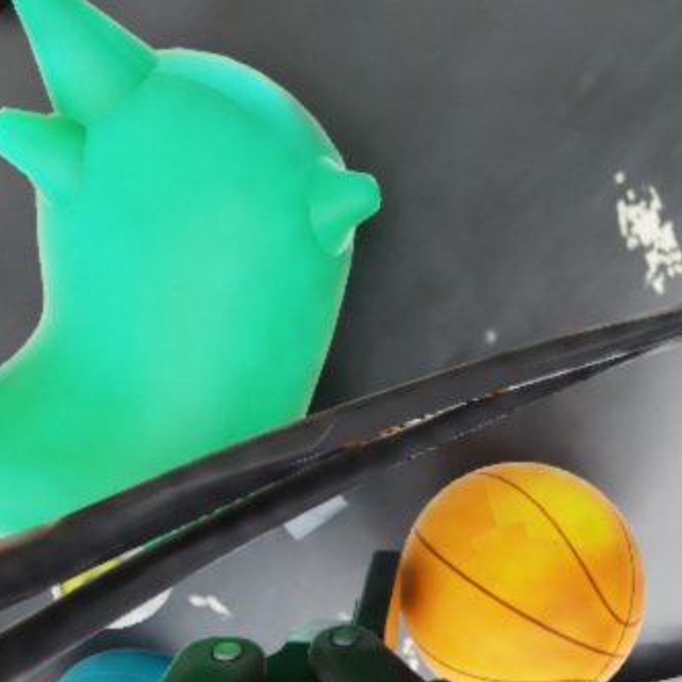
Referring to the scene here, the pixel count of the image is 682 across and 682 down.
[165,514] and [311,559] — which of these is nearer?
[165,514]

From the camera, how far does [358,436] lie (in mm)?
62

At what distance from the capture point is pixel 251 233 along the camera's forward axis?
0.129 m

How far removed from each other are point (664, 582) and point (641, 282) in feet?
0.304

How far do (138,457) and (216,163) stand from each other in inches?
2.28

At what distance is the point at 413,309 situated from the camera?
18.8 centimetres

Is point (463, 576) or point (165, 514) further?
point (463, 576)

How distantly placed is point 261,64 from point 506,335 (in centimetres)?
9.2

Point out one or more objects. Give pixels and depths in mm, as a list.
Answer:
- green toy [198, 194]: 127 mm
- orange toy basketball [541, 549]: 133 mm

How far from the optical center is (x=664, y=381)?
7.06 inches

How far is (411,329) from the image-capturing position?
0.189 metres

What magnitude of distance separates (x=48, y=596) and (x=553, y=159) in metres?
0.198

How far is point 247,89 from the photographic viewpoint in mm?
136

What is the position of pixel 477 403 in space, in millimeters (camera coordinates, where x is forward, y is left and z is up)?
(72, -15, -7)

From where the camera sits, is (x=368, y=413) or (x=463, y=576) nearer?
(x=368, y=413)

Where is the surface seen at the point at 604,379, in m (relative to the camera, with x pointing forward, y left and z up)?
(0.182, -0.076, -0.011)

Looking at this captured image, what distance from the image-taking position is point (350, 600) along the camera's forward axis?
20.0 centimetres

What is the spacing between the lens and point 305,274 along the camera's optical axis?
138 mm
